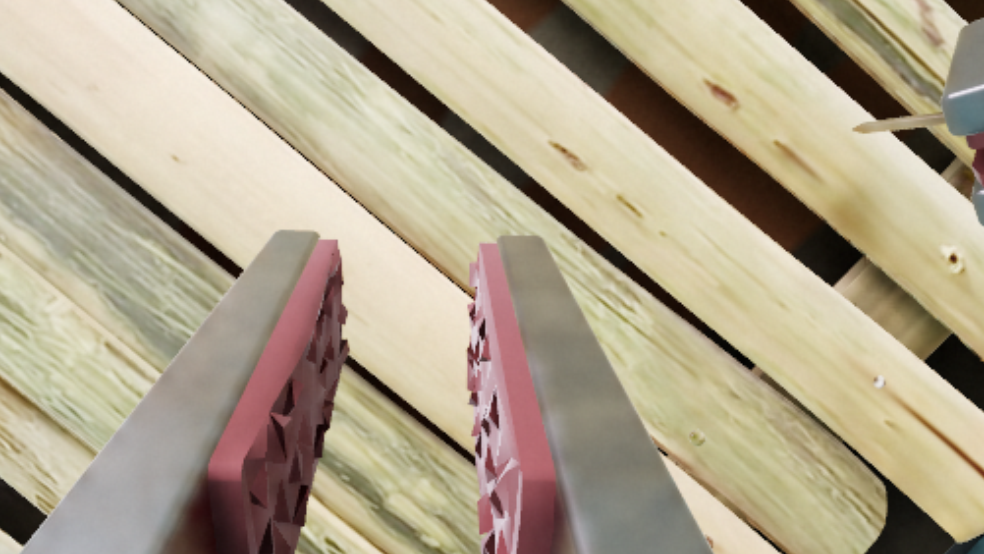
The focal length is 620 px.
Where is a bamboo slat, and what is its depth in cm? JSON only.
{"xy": [880, 197], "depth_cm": 15.2}
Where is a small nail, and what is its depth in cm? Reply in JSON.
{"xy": [861, 128], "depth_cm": 8.8}
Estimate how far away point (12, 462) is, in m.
0.162
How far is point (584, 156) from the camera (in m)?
0.151
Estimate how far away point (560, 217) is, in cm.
17.9
